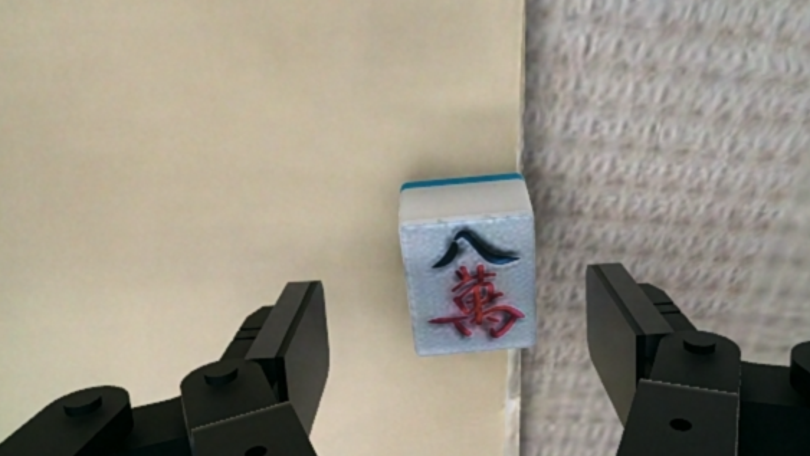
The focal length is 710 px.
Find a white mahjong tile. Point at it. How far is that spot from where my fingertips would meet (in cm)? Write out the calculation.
Where the fingertips would meet: at (457, 318), depth ~ 15.2 cm
White mahjong tile: at (481, 301), depth ~ 17.6 cm
Forward = object depth - fingertip depth = 17.6 - 15.2 = 2.4 cm
Right of the fingertips ~ 0.6 cm
Down from the fingertips ~ 0.1 cm
Total distance = sqrt(forward**2 + right**2 + down**2) = sqrt(2.4**2 + 0.6**2 + 0.1**2) = 2.5 cm
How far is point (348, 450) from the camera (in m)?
0.226
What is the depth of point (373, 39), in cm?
16.4
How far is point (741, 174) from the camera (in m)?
0.199
